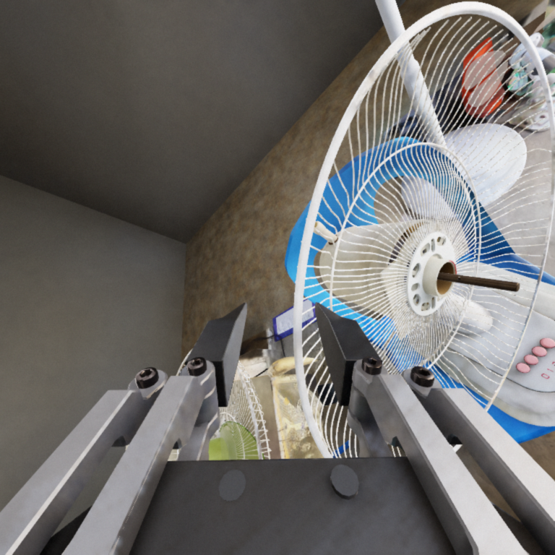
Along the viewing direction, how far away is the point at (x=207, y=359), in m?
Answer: 0.075
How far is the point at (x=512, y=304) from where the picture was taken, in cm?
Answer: 41.4
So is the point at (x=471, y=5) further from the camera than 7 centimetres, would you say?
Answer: yes
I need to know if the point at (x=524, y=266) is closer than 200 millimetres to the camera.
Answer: no
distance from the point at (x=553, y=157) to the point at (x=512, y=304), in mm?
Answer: 259
